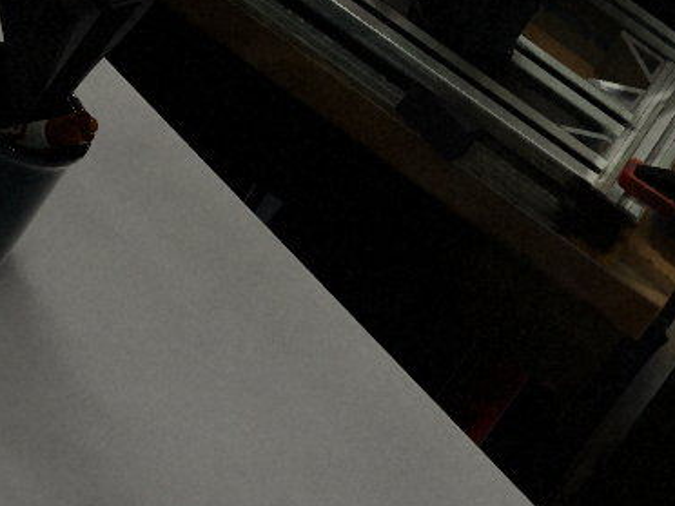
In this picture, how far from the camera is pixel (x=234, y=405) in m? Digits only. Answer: 3.55
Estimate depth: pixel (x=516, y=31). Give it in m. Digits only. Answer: 3.84
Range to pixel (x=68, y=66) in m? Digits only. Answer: 3.48
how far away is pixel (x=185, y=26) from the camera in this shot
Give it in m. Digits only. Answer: 3.85
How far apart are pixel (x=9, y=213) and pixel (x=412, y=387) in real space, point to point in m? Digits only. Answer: 0.31
